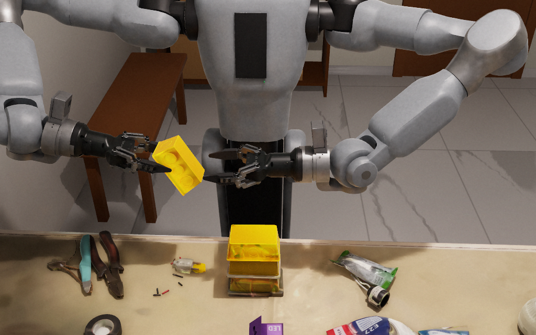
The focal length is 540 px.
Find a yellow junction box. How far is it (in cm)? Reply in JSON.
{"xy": [177, 150], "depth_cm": 103.7}
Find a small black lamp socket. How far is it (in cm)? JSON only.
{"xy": [377, 293], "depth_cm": 106.9}
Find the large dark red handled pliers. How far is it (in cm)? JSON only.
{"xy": [115, 267], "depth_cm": 115.7}
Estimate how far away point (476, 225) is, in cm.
258.7
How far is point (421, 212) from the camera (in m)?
2.669
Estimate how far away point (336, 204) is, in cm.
271.5
